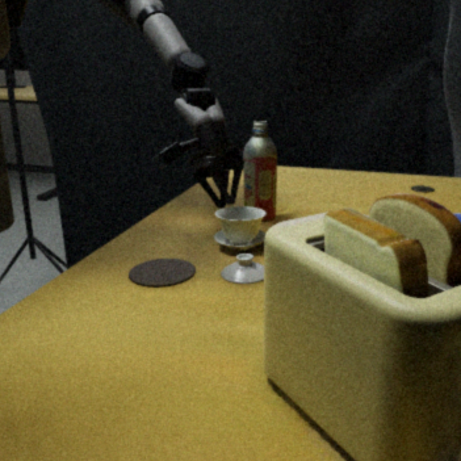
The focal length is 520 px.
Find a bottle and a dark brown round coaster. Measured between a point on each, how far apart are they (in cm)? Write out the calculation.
Bottle: pixel (265, 174), depth ≈ 99.6 cm
Dark brown round coaster: pixel (146, 271), depth ≈ 78.7 cm
Offset in the image plane ≈ 23.5 cm
Depth offset = 99.6 - 78.7 = 20.9 cm
Total distance = √(offset in the image plane² + depth offset²) = √(23.5² + 20.9²) = 31.4 cm
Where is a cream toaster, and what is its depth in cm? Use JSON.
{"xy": [381, 401], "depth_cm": 38.9}
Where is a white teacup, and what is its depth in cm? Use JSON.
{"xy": [241, 233], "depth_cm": 86.5}
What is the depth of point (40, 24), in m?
1.844
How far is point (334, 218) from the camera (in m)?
0.449
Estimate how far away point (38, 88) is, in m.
1.916
